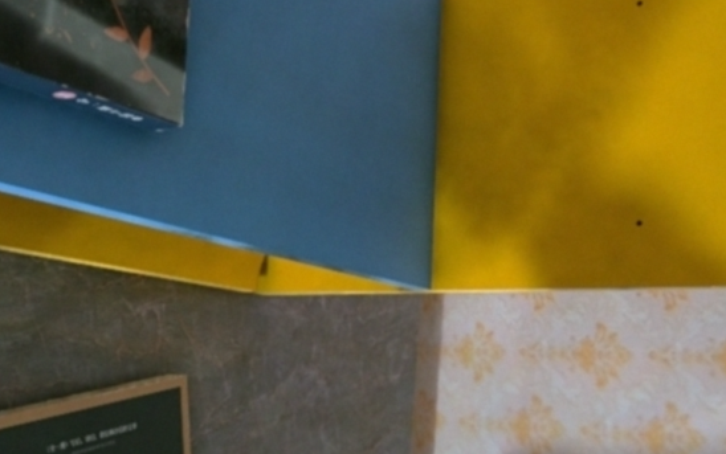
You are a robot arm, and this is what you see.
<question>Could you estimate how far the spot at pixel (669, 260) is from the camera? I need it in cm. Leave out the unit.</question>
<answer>45.3</answer>
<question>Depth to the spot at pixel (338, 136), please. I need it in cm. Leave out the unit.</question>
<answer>44.3</answer>
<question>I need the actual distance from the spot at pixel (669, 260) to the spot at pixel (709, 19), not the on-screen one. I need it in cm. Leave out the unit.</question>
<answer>13.4</answer>
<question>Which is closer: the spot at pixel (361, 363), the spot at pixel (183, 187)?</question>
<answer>spot at pixel (183, 187)</answer>
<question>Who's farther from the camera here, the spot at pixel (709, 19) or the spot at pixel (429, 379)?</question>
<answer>spot at pixel (429, 379)</answer>
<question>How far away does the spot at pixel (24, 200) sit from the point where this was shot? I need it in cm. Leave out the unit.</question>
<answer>42.8</answer>
